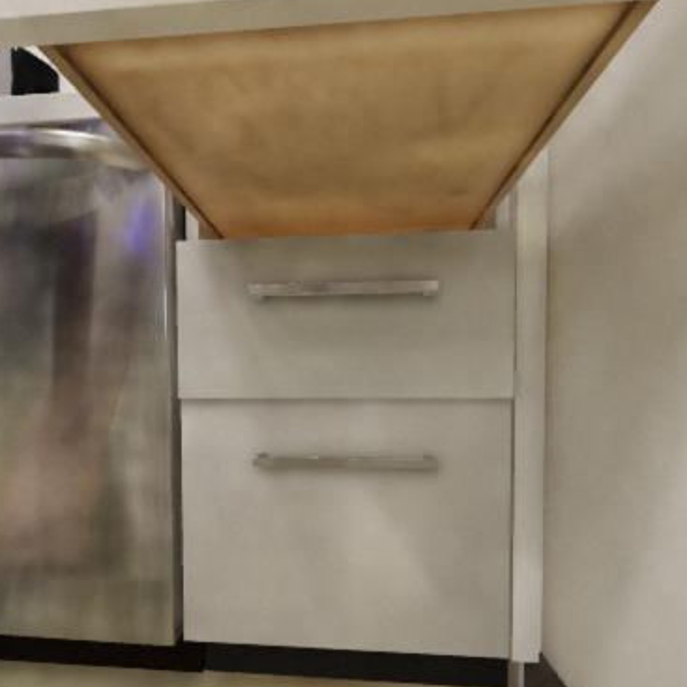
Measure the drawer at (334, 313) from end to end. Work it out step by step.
True span ≈ 44.6 cm
Opposite edges: (178, 313), (514, 313)
Span in the image = 514 − 178 = 336 px
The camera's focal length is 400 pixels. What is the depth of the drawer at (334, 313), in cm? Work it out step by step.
Depth = focal length × true span ÷ span in the image = 400 × 44.6 ÷ 336 = 53.1 cm
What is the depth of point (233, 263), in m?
0.541
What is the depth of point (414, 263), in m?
0.520
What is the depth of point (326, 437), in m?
0.544
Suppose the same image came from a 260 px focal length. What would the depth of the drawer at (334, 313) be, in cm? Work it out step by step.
Depth = focal length × true span ÷ span in the image = 260 × 44.6 ÷ 336 = 34.5 cm
